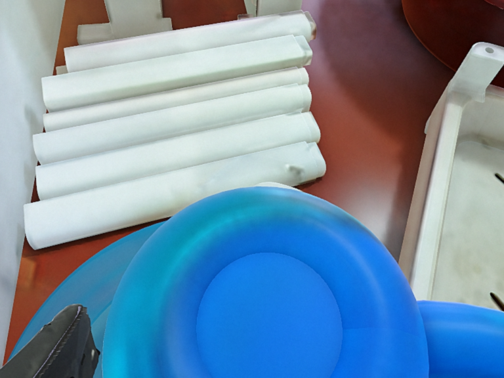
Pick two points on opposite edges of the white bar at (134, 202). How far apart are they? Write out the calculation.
Real span ≈ 23.0 cm
Opposite edges: (24, 228), (324, 160)
Span in the image = √((324 − 24)² + (228 − 160)²) = 308 px
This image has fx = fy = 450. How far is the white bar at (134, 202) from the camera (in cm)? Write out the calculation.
Distance from the camera = focal length × real span ÷ span in the image = 450 × 23.0 ÷ 308 = 33.6 cm
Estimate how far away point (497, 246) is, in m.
0.338
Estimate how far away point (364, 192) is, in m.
0.371
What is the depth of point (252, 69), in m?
0.397
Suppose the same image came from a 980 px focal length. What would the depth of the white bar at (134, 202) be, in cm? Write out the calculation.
Distance from the camera = focal length × real span ÷ span in the image = 980 × 23.0 ÷ 308 = 73.2 cm
